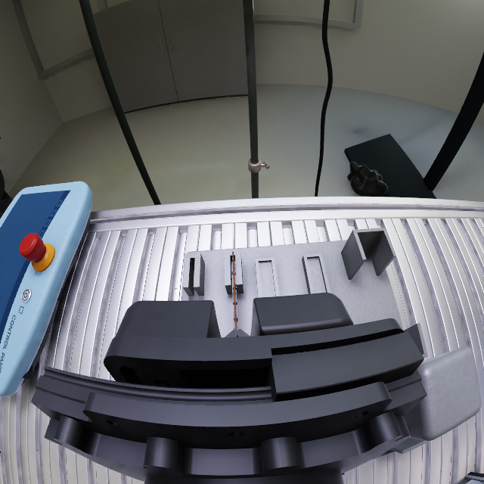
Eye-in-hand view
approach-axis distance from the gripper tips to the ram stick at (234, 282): 48 mm
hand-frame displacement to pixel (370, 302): 129 mm to the right / 19 mm down / 40 mm forward
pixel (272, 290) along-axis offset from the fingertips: 58 mm
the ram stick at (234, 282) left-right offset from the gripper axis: 1 mm to the left
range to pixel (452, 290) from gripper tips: 269 mm
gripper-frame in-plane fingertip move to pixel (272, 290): 34 mm to the right / 11 mm down
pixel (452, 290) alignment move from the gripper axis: 264 mm to the right / 25 mm down
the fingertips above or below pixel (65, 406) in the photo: above
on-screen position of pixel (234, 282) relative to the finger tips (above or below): above
